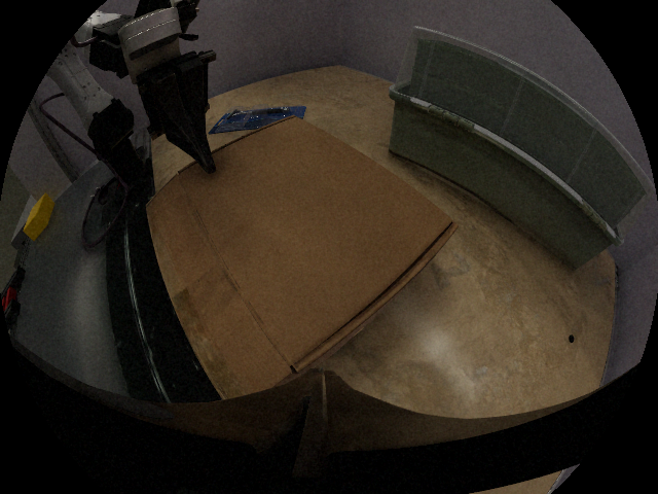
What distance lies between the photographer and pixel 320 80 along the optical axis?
1.849 feet

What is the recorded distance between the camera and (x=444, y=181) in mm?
306

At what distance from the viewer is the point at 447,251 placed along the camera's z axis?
0.806 feet

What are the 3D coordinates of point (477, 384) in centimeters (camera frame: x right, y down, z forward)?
(14.7, 13.5, 16.4)

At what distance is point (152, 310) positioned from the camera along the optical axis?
19.7cm

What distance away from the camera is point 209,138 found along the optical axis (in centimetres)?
38.4

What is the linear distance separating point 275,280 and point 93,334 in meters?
0.28

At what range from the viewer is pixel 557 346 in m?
0.17

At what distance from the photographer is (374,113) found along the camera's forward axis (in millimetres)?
431

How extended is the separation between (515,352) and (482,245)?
14.2 cm

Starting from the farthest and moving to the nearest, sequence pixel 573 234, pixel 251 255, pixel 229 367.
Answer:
pixel 573 234, pixel 251 255, pixel 229 367

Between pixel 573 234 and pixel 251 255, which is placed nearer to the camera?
pixel 251 255

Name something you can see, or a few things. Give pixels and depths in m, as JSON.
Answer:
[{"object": "grey green storage box", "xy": [508, 152], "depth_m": 0.201}, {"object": "brown cardboard box", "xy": [294, 197], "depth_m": 0.204}]

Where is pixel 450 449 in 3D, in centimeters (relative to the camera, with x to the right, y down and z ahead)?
(1.3, 2.2, 1.5)

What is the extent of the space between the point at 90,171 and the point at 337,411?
0.81m

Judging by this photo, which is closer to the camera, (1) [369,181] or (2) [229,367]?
(2) [229,367]

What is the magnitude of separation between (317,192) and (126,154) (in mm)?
397

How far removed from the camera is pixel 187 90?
0.14 m
